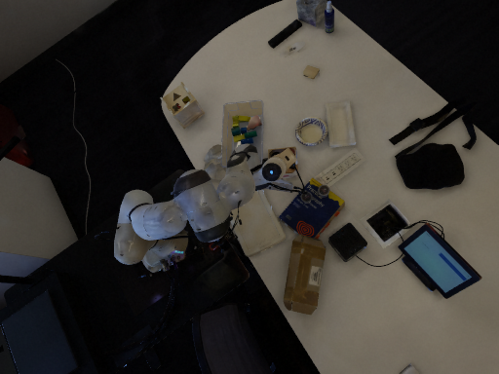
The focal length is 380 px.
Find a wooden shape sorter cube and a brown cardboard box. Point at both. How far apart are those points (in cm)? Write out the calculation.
Wooden shape sorter cube: pixel (172, 98), depth ≈ 189.6 cm
Brown cardboard box: pixel (314, 254), depth ≈ 157.6 cm
Gap in the image plane ≈ 98.4 cm
Depth gap = 189.6 - 157.6 = 32.0 cm
Distance = sqrt(gap in the image plane^2 + depth gap^2) = sqrt(98.4^2 + 32.0^2) = 103.5 cm
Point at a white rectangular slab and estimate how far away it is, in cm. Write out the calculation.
Pixel: (340, 114)
Edge pixels: (327, 126), (352, 122)
Apparent span = sqrt((352 - 327)^2 + (126 - 122)^2) = 25 px
True span ≈ 11.7 cm
Distance from the camera = focal length * true span / apparent span = 380 * 11.7 / 25 = 177.8 cm
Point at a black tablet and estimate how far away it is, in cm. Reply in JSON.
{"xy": [437, 268], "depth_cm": 142.9}
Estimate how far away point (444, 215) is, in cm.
158.2
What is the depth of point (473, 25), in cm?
261.1
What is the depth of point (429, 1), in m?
2.74
